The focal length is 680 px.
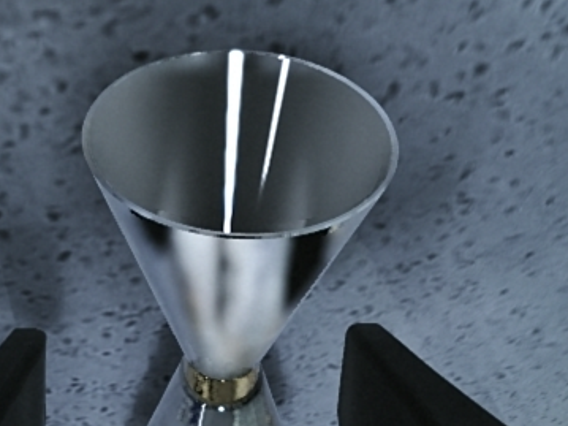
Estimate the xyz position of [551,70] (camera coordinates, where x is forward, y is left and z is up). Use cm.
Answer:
(13.4, -4.9, 2.7)

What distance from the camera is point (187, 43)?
0.336ft

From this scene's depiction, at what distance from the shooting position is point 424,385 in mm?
102

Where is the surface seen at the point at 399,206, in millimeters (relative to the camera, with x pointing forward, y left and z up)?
(148, -23, 2)

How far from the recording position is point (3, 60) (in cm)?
9.4

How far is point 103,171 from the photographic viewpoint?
0.089 metres

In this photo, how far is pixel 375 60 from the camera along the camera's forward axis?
0.387ft

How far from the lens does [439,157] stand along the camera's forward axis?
0.141m

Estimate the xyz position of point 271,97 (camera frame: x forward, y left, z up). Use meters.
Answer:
(0.107, 0.002, 0.018)

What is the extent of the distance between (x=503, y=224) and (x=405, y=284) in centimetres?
2.6

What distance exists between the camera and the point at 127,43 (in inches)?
3.89

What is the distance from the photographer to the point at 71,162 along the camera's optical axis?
11.1cm

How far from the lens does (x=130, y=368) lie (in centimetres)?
15.8
